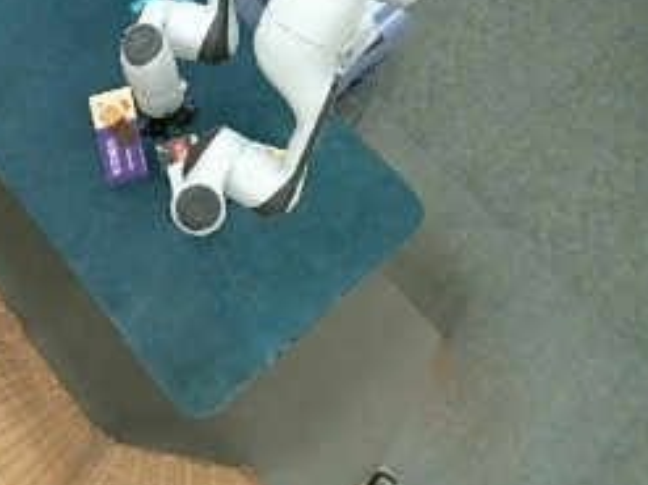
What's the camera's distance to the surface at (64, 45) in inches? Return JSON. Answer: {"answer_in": 43.7}
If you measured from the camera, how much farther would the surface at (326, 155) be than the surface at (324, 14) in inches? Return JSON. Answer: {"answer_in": 25.4}
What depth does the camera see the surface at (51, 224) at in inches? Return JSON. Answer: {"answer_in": 41.7}
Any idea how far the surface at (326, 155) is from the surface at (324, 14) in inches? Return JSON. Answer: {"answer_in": 25.5}
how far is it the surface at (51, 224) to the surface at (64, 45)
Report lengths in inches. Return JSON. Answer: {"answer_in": 17.9}
